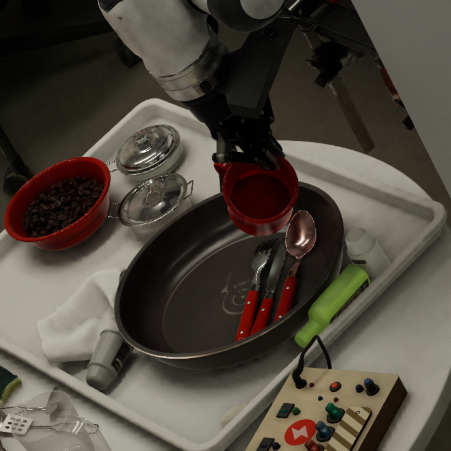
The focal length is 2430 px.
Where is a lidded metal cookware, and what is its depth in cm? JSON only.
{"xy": [147, 146], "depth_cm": 335.1}
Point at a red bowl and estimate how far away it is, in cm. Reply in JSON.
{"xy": [51, 242], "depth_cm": 328.1}
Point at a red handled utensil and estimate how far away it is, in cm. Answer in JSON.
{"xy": [305, 240], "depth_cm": 307.7}
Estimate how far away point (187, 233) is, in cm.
315.9
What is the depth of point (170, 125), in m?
3.38
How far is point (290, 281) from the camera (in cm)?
301.4
